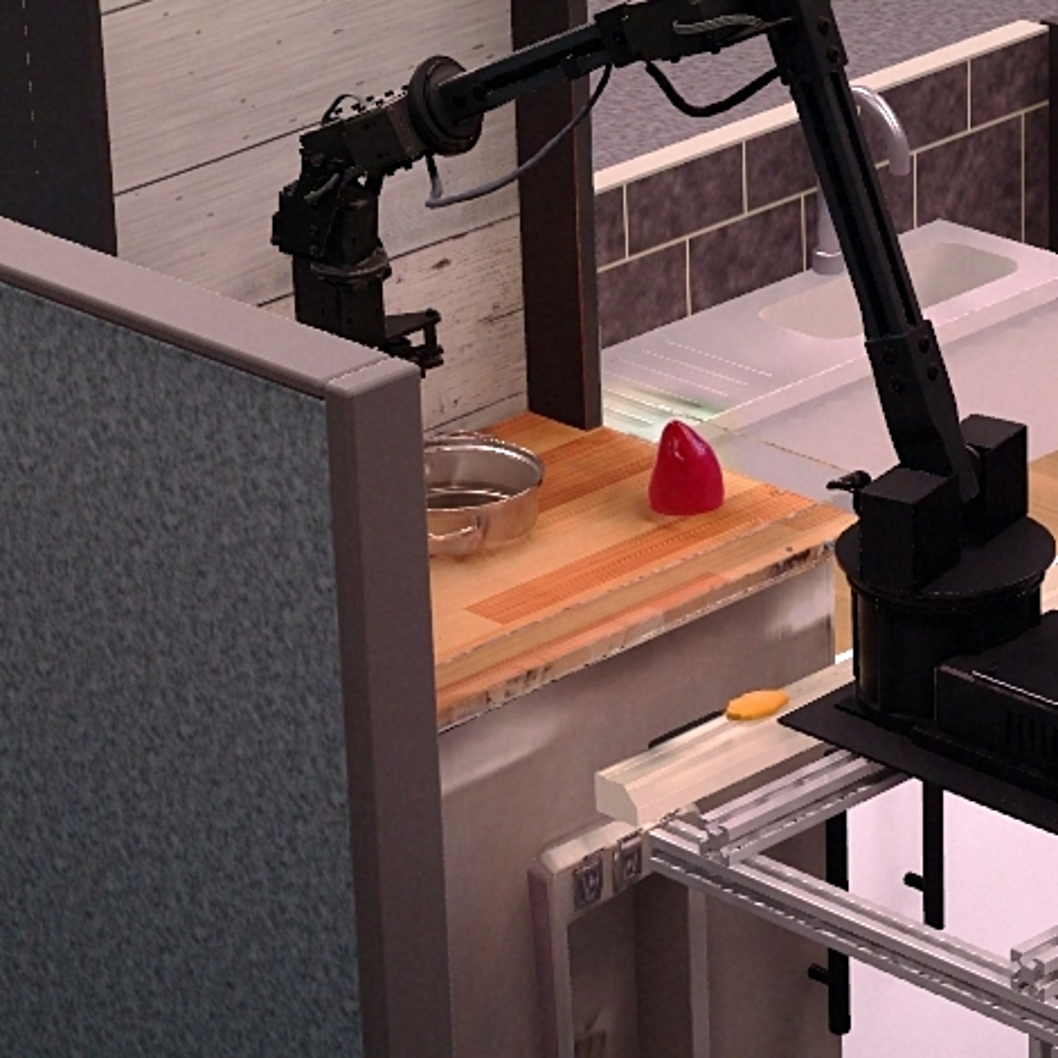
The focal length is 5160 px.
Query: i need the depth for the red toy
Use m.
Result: 2.75 meters
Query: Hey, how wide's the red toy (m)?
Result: 0.04 meters
